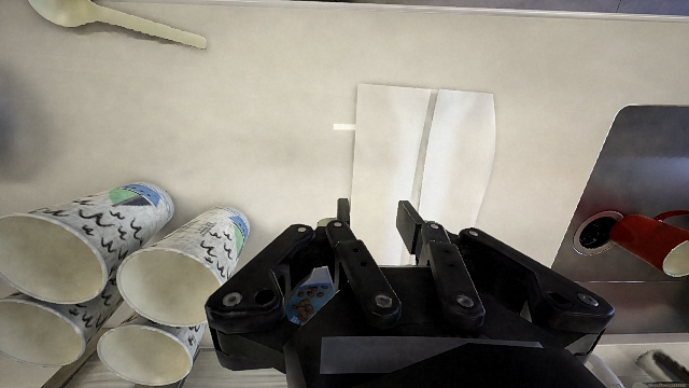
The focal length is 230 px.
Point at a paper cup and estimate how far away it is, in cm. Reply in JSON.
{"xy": [41, 263], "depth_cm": 21.3}
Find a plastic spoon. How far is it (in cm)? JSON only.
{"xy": [66, 8], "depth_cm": 21.7}
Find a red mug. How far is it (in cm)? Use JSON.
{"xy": [648, 246], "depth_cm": 46.4}
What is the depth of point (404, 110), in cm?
25.6
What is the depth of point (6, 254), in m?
0.195
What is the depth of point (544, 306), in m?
0.081
